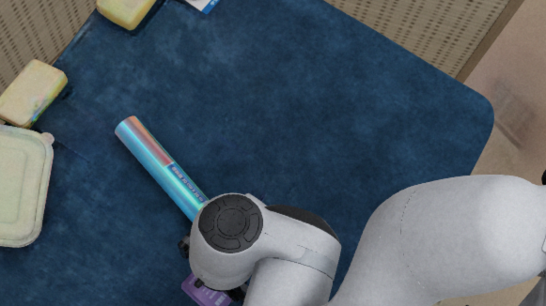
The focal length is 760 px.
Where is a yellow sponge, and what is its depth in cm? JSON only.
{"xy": [16, 108], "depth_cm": 123.0}
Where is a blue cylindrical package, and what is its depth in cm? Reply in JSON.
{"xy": [170, 173], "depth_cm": 122.6}
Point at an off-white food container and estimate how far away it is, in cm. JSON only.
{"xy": [3, 161], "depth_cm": 118.0}
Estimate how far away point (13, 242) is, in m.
1.143
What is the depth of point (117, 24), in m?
1.337
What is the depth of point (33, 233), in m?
1.151
